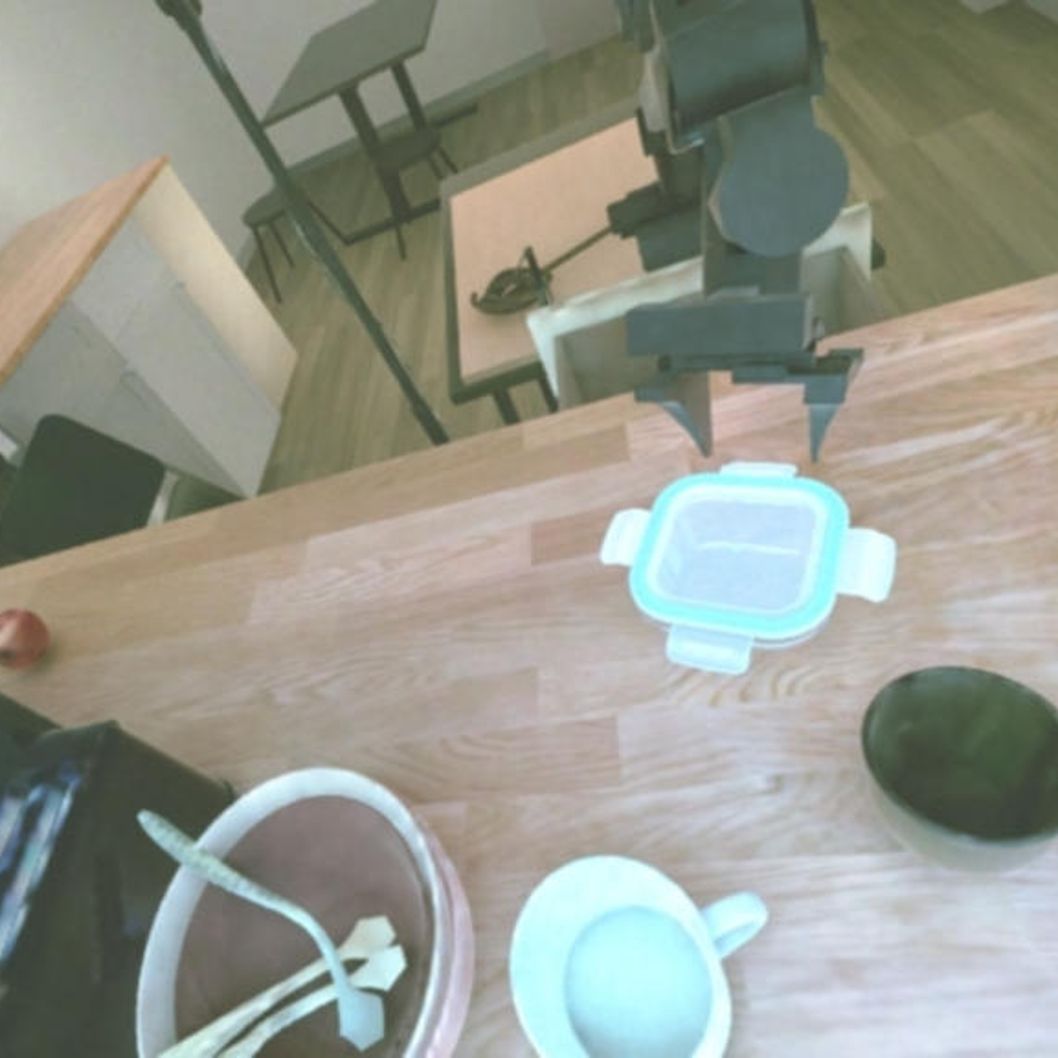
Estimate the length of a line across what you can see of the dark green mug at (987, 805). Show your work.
Actual span ≈ 9.3 cm
Opposite edges: (954, 872), (1043, 696)
Span in pixels = √((1043 − 954)² + (872 − 696)²) = 197 px
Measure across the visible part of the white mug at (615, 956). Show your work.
Actual span ≈ 11.3 cm
Opposite edges: (511, 956), (725, 956)
Span in pixels = 725 − 511 = 214 px
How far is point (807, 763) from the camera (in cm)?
43.9
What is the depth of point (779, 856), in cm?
41.3
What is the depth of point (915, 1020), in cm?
34.8
